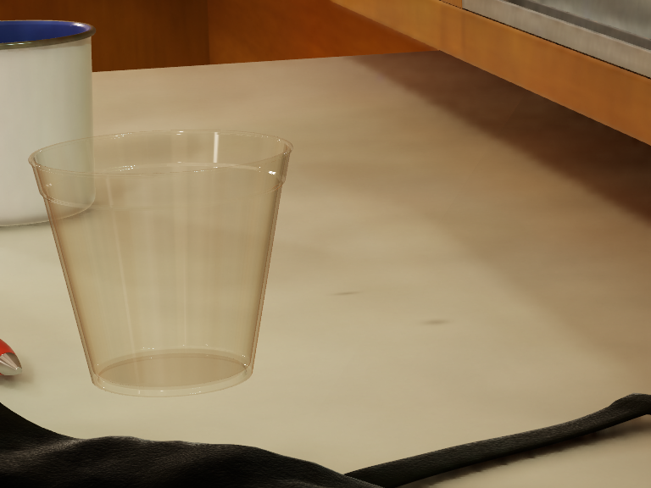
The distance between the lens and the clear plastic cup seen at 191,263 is 0.84 meters.
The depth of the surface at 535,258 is 1.06 meters.
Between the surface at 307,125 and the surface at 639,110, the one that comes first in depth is the surface at 639,110.
